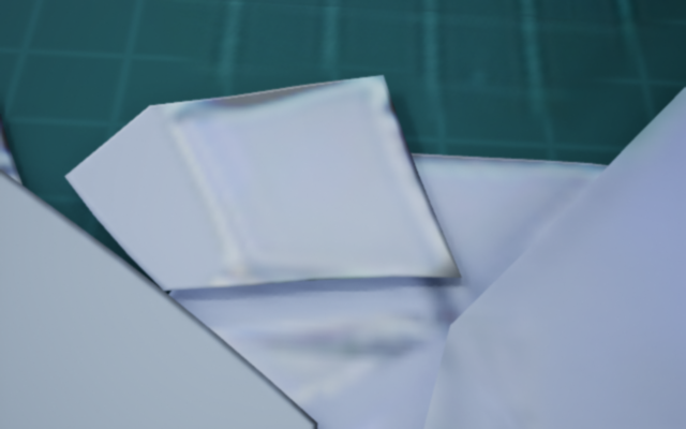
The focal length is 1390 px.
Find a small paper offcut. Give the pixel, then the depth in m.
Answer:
[292,201], 0.302 m

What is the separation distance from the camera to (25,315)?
0.274 m

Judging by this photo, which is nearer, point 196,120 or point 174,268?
point 174,268

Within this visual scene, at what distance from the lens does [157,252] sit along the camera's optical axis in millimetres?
290

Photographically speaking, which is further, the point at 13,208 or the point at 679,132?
the point at 679,132

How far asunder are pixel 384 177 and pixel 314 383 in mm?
58

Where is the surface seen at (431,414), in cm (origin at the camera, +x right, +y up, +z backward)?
(1.7, -3.8, -26.2)

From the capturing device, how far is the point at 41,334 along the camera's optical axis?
0.271m

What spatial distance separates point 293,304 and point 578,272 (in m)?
0.060

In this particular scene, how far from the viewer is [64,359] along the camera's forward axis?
0.267m

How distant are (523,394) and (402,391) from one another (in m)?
0.023

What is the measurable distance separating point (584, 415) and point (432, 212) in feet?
0.195

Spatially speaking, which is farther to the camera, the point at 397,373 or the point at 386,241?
the point at 386,241

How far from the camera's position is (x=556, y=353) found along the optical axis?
0.275 m

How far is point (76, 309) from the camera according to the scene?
275 mm

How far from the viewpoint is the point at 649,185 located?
12.24 inches

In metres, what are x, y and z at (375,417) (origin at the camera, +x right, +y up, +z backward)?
(0.006, -0.039, -0.265)

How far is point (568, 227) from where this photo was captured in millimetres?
300
